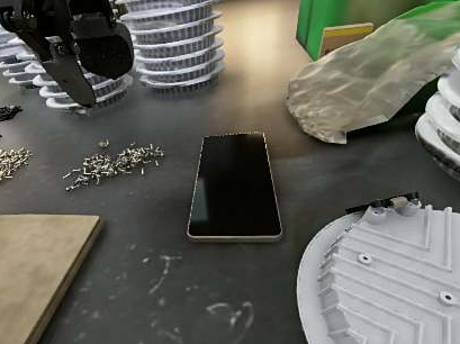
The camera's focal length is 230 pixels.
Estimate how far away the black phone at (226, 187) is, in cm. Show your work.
Actual span ≈ 7.9 cm
Edge pixels: (194, 187), (274, 187)
Span in the image = 274 − 194 = 80 px
Distance from the camera = focal length × actual span ÷ span in the image = 230 × 7.9 ÷ 80 = 22.7 cm
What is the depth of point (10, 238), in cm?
21.8
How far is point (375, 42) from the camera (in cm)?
32.1
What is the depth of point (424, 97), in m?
0.32
